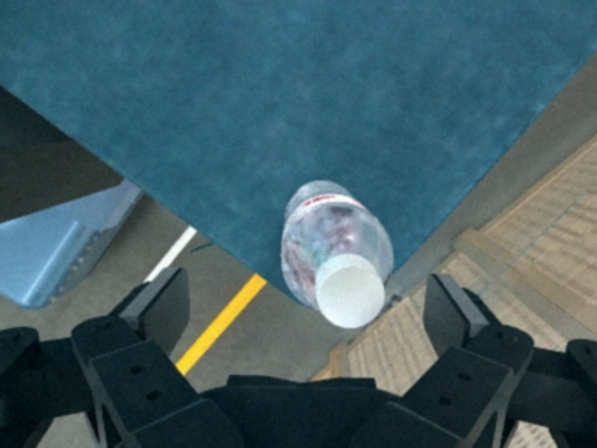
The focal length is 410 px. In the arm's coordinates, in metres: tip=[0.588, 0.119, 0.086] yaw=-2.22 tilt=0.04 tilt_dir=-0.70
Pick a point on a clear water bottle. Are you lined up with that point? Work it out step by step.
Clear water bottle: pixel (325, 226)
Going straight down, the gripper lands at: (310, 232)
Gap right in the picture ≈ 0.008 m
Gap up in the picture ≈ 0.004 m
Picture right, in the arm's axes = (cos(yaw), sin(yaw)) = (cos(-2.22), sin(-2.22)) = (-0.605, -0.797)
Picture up, in the arm's axes = (-sin(yaw), cos(yaw)) = (0.797, -0.605)
Move = gap right × picture right + gap up × picture up = 0.008 × (-0.605, -0.797) + 0.004 × (0.797, -0.605) = (-0.002, -0.009) m
New position = tip + move = (0.588, 0.119) + (-0.002, -0.009) = (0.586, 0.110) m
Length of the move = √((-0.002)² + (-0.009)²) = 0.009 m
Lined up (within 0.02 m)? 0.009 < 0.02, so yes
